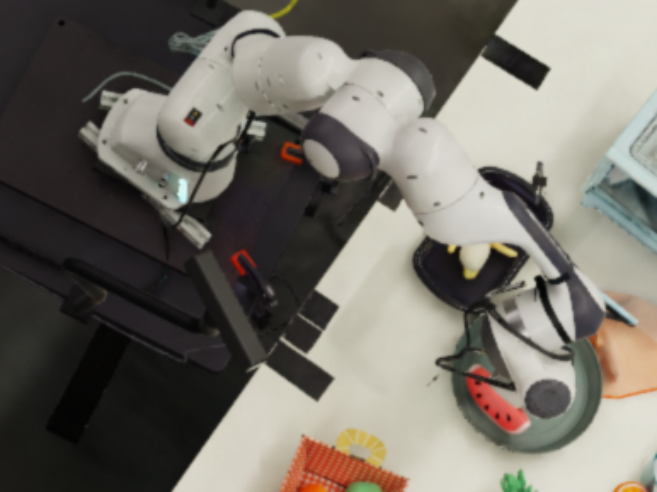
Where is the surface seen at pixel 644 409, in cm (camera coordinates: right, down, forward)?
(51.2, 26.5, 445.0)

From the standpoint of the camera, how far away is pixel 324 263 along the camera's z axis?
528.1 cm

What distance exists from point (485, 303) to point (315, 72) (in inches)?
16.48

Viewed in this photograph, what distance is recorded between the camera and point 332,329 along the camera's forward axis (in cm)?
440.0

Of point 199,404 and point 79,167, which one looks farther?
point 199,404

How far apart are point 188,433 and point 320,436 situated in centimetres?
82.5

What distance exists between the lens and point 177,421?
512.8cm

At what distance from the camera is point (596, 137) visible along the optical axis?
15.067ft

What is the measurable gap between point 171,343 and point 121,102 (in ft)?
1.305

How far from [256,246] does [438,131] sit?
721 mm

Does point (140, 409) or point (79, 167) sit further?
point (140, 409)

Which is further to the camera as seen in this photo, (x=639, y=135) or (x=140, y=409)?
(x=140, y=409)

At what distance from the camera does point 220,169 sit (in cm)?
435.2

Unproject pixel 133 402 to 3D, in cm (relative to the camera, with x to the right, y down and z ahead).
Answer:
(-36.2, 29.1, 512.5)

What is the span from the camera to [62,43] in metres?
4.506

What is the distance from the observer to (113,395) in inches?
201.66

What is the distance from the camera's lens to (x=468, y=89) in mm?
4579

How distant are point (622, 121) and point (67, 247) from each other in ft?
3.135

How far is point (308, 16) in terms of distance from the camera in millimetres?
5443

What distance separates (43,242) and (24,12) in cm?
39.7

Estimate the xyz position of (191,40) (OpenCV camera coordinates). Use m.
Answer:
(-0.226, -0.339, 4.542)
